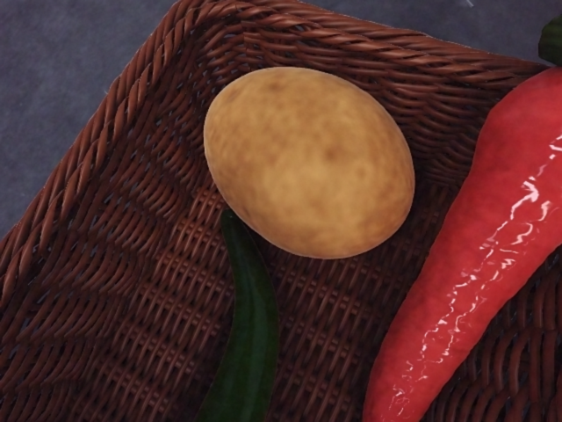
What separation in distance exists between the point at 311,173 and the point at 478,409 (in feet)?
0.30

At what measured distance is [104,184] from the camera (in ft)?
0.44

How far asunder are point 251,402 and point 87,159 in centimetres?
10.8

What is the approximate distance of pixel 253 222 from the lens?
4.69 inches

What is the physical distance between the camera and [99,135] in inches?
5.14

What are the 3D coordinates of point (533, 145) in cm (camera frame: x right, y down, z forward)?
(6.9, -1.8, 8.8)

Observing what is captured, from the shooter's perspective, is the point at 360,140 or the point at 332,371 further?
the point at 332,371

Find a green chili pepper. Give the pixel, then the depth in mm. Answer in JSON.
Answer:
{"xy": [245, 369], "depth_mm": 118}

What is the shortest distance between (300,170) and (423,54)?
0.227 ft

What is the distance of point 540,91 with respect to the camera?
0.09 metres

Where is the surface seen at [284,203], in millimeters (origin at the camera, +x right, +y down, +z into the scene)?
(1, -2, 106)

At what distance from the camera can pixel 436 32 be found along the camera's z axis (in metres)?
0.20

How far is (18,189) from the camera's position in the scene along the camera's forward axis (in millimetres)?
203

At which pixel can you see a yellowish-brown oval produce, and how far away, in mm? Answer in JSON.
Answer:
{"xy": [277, 144], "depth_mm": 105}

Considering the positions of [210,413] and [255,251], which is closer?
[210,413]

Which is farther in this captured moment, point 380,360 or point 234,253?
point 234,253

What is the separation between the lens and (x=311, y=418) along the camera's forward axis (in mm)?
131

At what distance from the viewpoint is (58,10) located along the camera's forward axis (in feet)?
0.84

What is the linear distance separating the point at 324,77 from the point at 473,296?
0.09 meters
